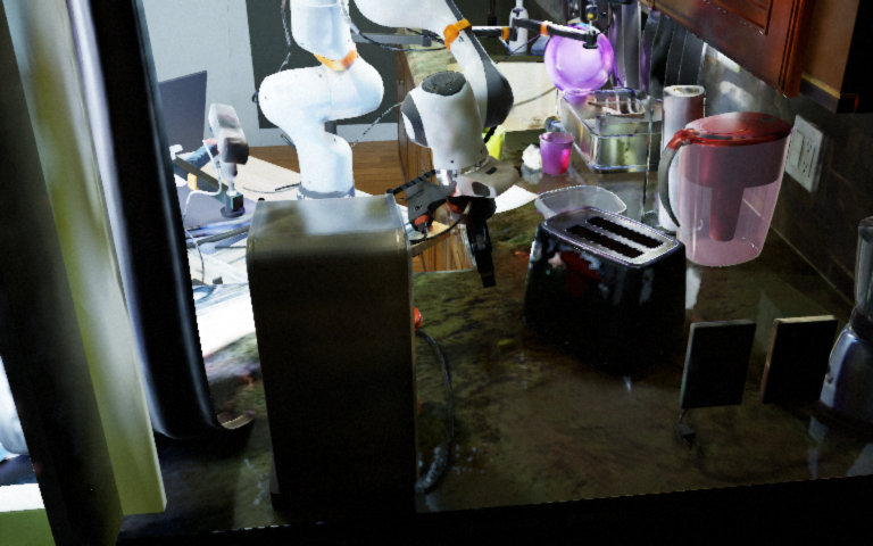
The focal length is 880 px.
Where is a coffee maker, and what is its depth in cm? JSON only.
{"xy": [306, 317], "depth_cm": 99.3}
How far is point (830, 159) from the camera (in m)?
1.606
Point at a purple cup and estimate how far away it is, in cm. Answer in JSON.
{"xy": [562, 145], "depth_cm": 206.2}
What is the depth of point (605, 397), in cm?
132.8
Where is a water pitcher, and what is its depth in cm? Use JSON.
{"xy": [731, 184], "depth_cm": 159.9}
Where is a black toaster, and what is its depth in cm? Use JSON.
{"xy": [584, 256], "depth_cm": 135.4}
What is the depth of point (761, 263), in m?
1.703
